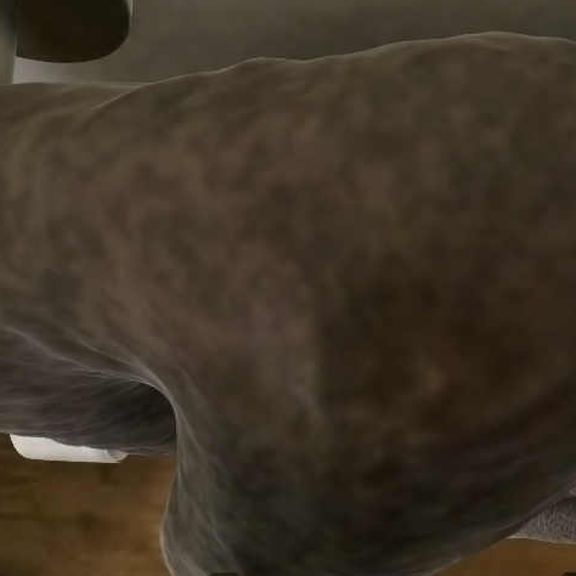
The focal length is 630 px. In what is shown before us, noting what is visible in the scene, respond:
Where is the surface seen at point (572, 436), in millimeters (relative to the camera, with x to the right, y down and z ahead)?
(42, 21, 84)

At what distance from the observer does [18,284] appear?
0.375ft

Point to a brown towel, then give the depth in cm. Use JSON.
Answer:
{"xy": [468, 340], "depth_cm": 8.1}

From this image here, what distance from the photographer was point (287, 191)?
92mm

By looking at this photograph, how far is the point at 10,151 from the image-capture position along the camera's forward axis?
0.112m

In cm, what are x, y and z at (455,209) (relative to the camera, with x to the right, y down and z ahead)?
(2.2, -1.0, 8.2)

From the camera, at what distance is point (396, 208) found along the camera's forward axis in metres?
0.085

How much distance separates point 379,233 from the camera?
0.086 meters

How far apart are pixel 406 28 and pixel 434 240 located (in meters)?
0.103

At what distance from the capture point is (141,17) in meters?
0.181

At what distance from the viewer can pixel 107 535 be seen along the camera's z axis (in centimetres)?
122.8

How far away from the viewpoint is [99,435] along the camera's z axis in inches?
9.35

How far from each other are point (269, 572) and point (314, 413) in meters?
0.058
